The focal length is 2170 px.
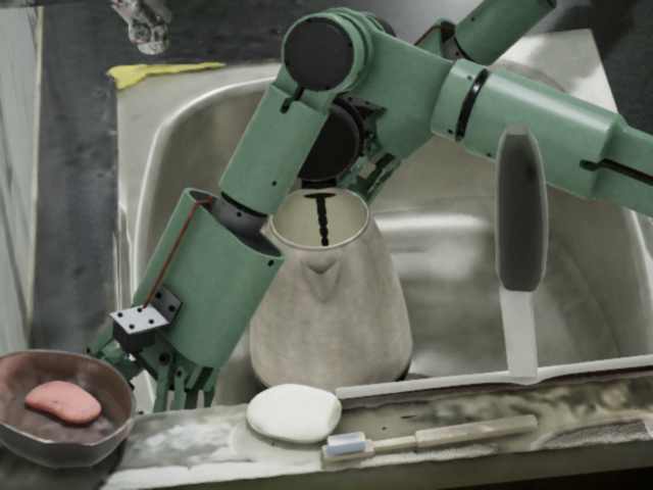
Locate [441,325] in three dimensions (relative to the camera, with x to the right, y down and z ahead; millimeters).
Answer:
(109, 76, 2069)

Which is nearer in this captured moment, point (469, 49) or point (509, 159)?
point (509, 159)

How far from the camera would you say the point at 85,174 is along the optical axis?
6.470 feet

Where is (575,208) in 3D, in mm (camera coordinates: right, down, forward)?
(234, -34, 2039)

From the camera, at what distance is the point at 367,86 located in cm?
153.1

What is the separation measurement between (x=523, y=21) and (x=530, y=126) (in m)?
0.414

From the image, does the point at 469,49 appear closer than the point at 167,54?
Yes

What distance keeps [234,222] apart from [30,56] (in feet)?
1.923

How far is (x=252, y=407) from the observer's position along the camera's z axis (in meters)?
1.467

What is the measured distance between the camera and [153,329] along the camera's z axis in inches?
60.24

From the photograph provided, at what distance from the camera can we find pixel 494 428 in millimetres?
1436

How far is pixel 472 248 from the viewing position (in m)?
2.138

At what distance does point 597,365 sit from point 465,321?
633 mm

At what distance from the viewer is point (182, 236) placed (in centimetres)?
153.8

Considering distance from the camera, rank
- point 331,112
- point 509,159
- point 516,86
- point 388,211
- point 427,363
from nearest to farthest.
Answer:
point 509,159 < point 516,86 < point 331,112 < point 427,363 < point 388,211

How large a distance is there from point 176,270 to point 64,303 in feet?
1.023

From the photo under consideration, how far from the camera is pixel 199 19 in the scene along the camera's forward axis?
2.153m
